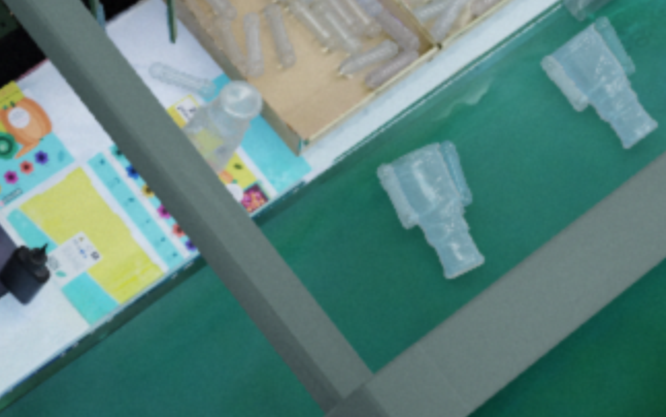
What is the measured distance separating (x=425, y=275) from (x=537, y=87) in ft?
1.220

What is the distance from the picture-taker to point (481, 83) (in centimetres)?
395.4

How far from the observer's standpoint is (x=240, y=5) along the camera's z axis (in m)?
3.828

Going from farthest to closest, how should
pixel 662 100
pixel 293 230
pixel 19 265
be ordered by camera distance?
pixel 662 100
pixel 293 230
pixel 19 265

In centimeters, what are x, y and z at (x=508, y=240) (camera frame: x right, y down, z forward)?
(25.0, 4.6, 386.9)

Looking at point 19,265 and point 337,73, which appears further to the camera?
point 337,73

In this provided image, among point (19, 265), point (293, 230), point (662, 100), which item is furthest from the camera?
point (662, 100)

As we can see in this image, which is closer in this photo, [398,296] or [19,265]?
[19,265]

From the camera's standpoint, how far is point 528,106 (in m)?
3.969

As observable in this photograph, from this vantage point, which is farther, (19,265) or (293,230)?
(293,230)

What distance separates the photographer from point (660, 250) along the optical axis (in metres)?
2.288

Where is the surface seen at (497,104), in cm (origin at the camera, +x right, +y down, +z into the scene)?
(24.1, -15.2, 395.1)

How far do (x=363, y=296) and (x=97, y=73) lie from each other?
157.1 centimetres

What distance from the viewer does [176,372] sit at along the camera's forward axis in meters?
3.605

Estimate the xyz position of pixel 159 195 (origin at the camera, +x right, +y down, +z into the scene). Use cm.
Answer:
(-14.2, -1.1, 222.5)

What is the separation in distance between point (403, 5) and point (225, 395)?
64.2cm

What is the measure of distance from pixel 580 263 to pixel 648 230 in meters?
0.077

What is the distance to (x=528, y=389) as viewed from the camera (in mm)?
3800

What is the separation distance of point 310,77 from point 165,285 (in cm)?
38.9

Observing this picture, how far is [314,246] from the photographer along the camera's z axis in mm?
3752

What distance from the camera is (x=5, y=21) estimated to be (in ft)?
13.965

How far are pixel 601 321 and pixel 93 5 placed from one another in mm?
928

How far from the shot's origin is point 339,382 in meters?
2.188
